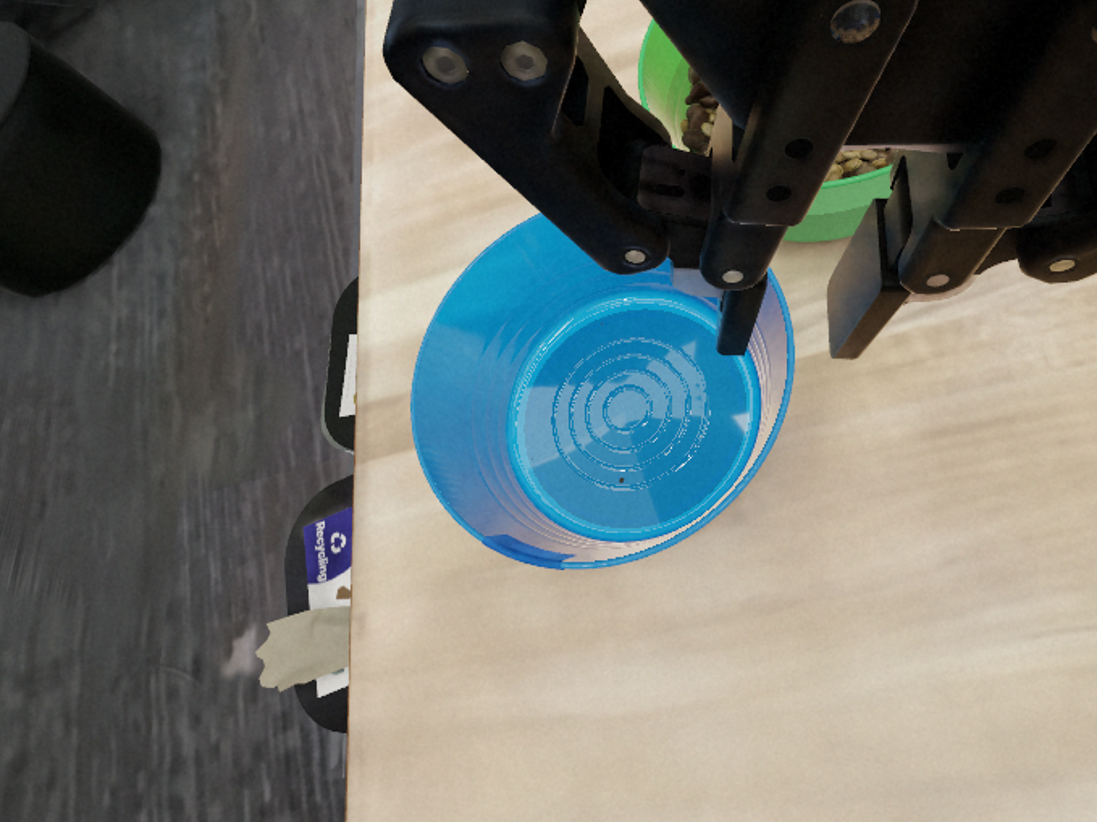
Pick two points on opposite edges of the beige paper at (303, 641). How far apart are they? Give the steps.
Physical size ≈ 8.1 cm
Edges: (294, 614), (316, 677)
Size in the image = √((316 - 294)² + (677 - 614)²) = 67 px
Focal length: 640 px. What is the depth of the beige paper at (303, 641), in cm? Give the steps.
Depth = focal length × physical size / size in the image = 640 × 8.1 / 67 = 77.4 cm
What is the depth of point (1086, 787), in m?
0.162
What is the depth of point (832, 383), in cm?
21.6
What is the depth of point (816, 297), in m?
0.228
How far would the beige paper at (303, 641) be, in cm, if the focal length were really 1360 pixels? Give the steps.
Depth = focal length × physical size / size in the image = 1360 × 8.1 / 67 = 164.4 cm
